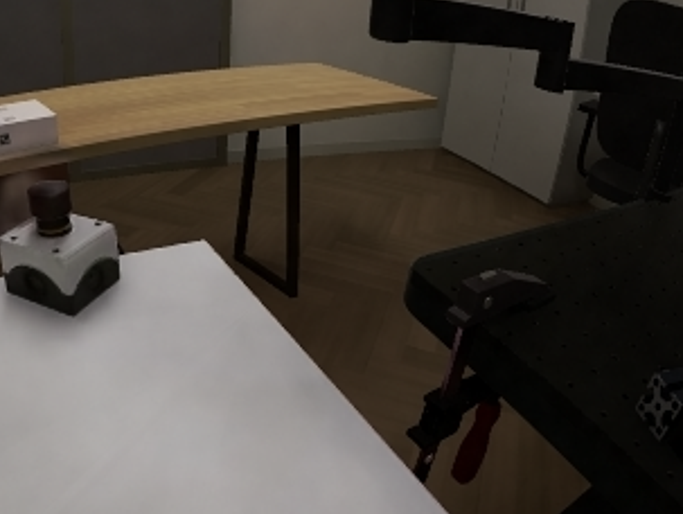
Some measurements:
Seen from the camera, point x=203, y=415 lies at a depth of 0.35 meters.
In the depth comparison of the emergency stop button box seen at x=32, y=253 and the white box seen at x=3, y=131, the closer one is the emergency stop button box.
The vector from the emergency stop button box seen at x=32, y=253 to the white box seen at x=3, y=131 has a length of 0.59 meters.
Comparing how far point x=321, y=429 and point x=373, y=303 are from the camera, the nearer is point x=321, y=429.
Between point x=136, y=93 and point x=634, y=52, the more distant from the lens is point x=634, y=52.
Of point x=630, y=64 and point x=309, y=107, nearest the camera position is point x=309, y=107.
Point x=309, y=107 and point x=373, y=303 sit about 0.77 meters from each other.
